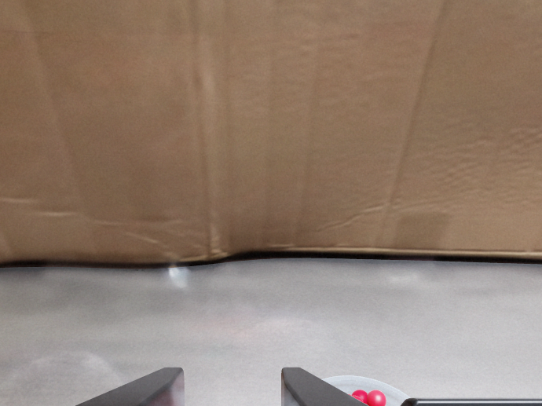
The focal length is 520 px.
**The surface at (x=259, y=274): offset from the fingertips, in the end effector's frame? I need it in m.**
Right 0.004 metres / down 0.052 metres / forward 0.368 metres.

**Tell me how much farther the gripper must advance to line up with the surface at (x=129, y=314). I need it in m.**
0.330 metres.

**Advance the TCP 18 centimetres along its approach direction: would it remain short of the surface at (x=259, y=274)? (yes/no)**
Yes.

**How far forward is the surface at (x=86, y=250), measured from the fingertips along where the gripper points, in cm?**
34.9 centimetres.

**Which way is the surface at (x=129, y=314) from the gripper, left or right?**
Left.

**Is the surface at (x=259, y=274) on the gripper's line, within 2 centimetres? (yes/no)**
No.

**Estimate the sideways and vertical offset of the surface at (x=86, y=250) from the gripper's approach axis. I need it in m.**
Left 0.149 metres / down 0.027 metres.

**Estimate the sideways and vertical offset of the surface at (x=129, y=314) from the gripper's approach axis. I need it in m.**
Left 0.108 metres / down 0.079 metres.

